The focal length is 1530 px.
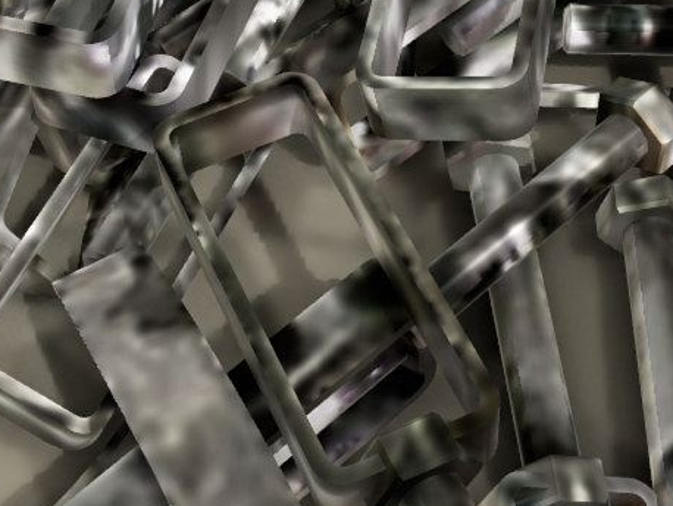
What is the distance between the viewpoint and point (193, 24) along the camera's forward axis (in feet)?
0.991

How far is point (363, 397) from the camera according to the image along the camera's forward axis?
265 mm

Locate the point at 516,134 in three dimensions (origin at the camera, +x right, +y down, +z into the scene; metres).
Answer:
(0.030, -0.020, 0.256)

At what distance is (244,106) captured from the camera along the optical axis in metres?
0.252

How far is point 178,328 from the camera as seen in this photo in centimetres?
24.0

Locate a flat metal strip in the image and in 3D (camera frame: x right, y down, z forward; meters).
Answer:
(238,468), at (-0.014, 0.032, 0.225)

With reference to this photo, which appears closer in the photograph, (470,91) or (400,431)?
(400,431)

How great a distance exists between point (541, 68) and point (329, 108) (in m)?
0.039

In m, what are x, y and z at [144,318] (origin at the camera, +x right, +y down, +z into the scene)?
(-0.031, 0.010, 0.243)

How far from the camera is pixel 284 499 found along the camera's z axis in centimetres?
22.3

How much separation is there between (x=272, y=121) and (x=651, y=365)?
7.6 cm

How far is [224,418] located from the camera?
22.9 centimetres

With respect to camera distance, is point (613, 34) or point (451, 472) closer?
point (451, 472)

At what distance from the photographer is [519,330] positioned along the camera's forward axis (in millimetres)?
263

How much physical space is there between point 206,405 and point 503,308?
0.062 meters

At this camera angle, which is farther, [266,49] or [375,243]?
[266,49]

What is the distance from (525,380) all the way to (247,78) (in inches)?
3.28

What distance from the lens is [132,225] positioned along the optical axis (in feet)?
0.902
